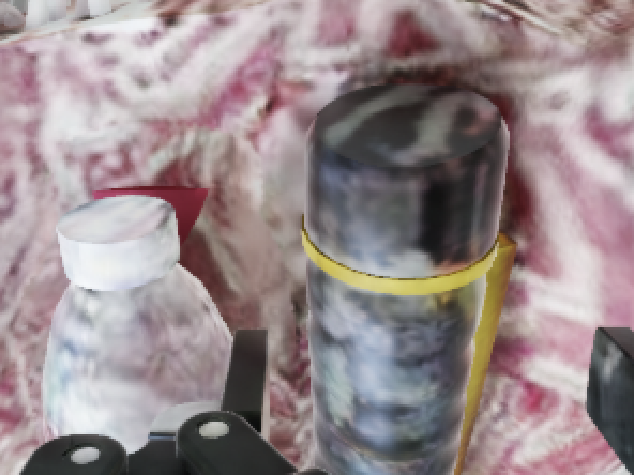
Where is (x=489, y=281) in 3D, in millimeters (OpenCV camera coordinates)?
(45, 12, 196)

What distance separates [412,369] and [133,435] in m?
0.07

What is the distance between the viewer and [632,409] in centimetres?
14.4

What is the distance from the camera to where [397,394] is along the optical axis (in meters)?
0.19

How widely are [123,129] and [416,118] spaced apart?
0.09 m

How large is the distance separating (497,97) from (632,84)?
33 millimetres

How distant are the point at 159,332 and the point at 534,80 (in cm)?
11.5

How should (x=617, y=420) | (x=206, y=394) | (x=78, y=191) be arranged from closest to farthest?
(x=617, y=420), (x=206, y=394), (x=78, y=191)

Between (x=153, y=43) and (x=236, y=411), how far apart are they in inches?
4.33

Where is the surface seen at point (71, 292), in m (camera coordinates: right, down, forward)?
(-0.064, 0.014, 0.194)

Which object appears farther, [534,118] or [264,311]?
[264,311]

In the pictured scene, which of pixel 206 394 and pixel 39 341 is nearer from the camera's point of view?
pixel 206 394

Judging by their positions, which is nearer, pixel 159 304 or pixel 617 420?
pixel 617 420

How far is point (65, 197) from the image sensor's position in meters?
0.22

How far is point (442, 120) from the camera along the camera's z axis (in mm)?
182

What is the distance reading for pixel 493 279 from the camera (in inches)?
7.76

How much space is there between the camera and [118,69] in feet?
0.66

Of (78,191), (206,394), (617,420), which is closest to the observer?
(617,420)

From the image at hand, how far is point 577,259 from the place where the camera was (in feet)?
0.68

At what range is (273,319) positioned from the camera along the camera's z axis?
9.06 inches

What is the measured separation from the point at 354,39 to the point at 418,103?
24mm

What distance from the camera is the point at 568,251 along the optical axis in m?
0.21

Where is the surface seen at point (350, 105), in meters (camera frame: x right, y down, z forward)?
(0.008, -0.034, 0.191)
